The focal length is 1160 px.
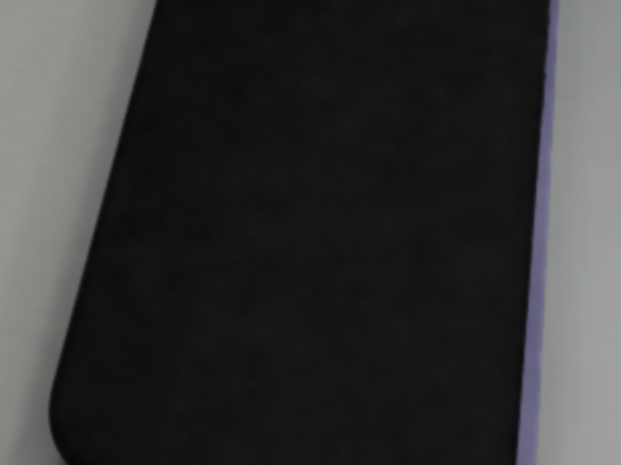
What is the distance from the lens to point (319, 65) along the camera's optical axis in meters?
0.216

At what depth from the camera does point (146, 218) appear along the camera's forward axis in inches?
7.87

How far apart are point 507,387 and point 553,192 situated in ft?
0.198

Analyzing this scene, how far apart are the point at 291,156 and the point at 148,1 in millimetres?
71

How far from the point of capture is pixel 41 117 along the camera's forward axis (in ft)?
0.790

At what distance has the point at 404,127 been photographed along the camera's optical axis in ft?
0.688

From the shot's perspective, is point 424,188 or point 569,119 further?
point 569,119

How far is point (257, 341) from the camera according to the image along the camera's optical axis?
0.190 metres

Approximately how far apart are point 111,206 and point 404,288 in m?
0.053

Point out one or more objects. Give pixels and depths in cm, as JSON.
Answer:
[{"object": "black phone", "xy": [325, 208], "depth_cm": 20.2}]

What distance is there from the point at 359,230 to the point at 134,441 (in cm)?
5.3

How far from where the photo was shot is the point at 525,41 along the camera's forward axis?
0.719ft

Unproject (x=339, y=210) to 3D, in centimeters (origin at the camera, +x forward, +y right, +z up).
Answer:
(20.1, 0.5, 0.4)

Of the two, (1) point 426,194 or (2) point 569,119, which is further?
(2) point 569,119

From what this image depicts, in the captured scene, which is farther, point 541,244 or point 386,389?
point 541,244

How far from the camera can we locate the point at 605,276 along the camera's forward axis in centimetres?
22.6

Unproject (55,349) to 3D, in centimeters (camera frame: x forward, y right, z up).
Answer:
(21.6, -4.8, -2.2)

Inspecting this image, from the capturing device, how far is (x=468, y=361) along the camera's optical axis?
0.620ft
